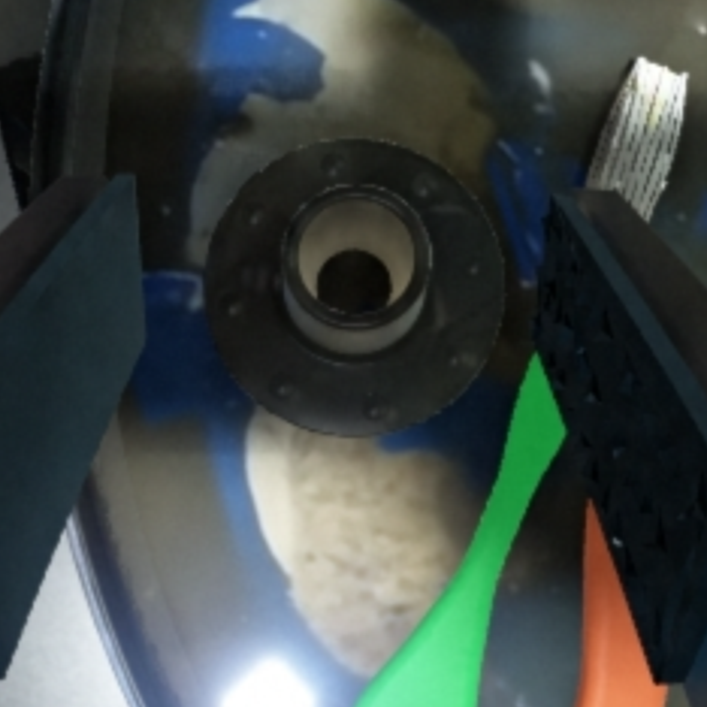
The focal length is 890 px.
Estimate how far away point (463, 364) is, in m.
0.16
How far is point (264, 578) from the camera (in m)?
0.16
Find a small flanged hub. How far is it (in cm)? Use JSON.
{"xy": [403, 206], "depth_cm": 12.6}
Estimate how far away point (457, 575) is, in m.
0.15
